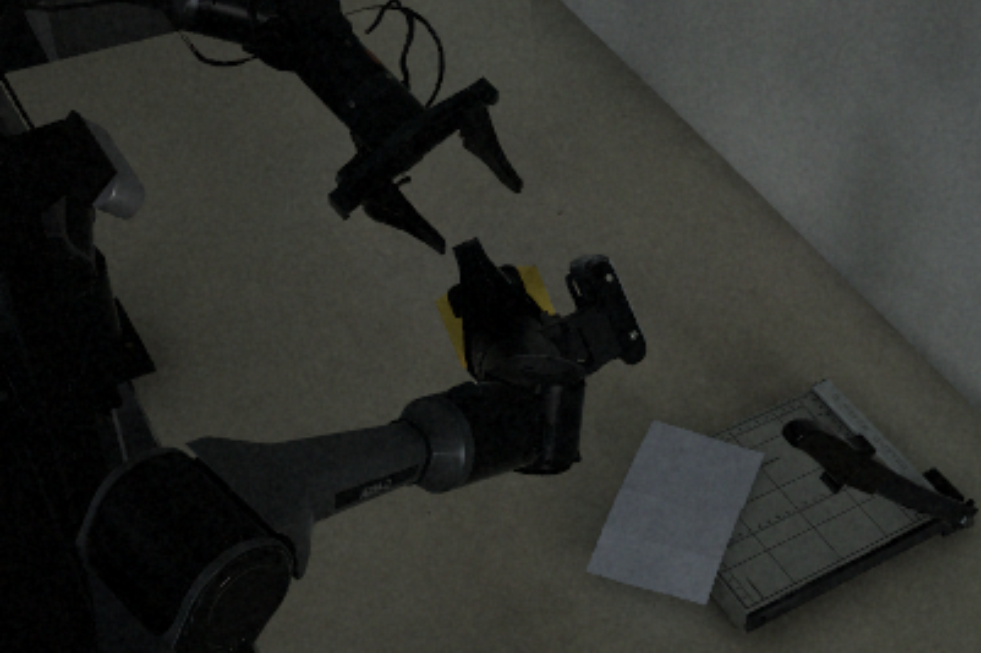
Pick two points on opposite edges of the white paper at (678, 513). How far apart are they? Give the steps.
True span ≈ 10.5 cm
Opposite edges: (619, 490), (730, 534)
Apparent span = √((730 − 619)² + (534 − 490)²) = 119 px
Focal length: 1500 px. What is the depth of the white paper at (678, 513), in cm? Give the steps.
Distance from the camera = focal length × true span ÷ apparent span = 1500 × 10.5 ÷ 119 = 132.4 cm
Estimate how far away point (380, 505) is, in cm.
132.8
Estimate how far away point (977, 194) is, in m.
1.40
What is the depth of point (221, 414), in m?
1.40
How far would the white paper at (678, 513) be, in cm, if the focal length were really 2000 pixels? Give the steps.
Distance from the camera = focal length × true span ÷ apparent span = 2000 × 10.5 ÷ 119 = 176.5 cm
